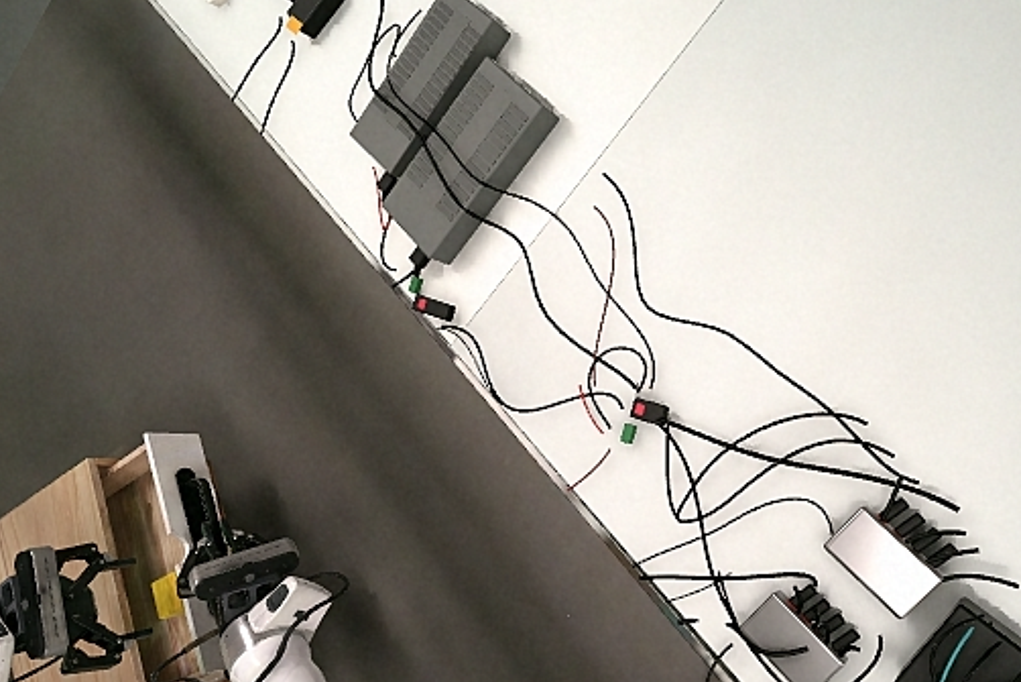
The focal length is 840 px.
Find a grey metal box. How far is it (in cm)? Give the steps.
Pixel: (478, 129)
Edge pixels: (449, 186), (524, 86)
Apparent size = √((524 - 449)² + (186 - 86)²) = 125 px
Physical size ≈ 15.4 cm
Depth = focal length × physical size / apparent size = 840 × 15.4 / 125 = 103.5 cm
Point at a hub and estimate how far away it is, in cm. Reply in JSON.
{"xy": [771, 634], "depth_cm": 87.1}
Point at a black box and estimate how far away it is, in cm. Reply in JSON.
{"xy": [1011, 648], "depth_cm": 73.5}
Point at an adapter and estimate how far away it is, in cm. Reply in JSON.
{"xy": [308, 13], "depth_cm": 124.9}
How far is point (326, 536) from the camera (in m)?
1.201
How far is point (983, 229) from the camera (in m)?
0.823
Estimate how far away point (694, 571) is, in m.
0.941
